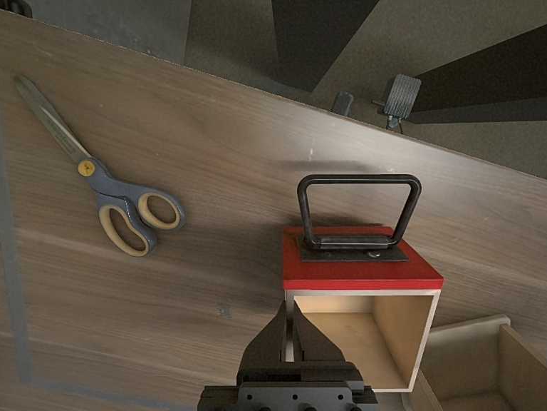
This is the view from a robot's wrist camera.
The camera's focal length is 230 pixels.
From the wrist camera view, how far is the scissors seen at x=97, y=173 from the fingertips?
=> 227 mm
